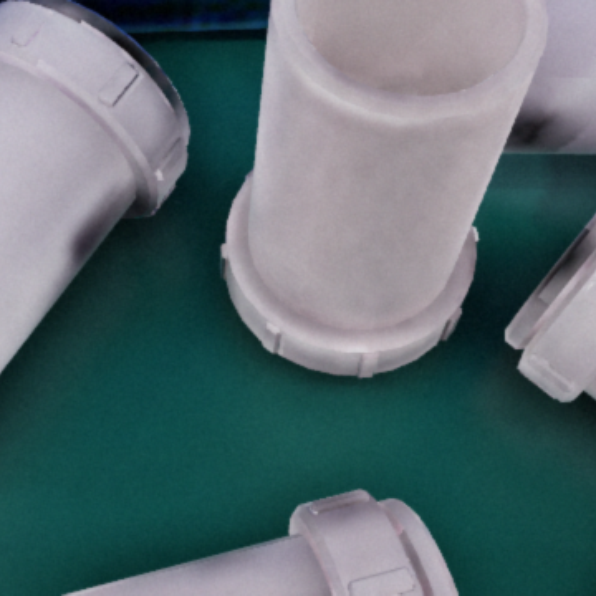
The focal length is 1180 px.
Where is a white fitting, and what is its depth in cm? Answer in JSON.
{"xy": [404, 144], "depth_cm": 10.2}
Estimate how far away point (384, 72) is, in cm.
12.8
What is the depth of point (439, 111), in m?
0.099
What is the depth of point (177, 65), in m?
0.164
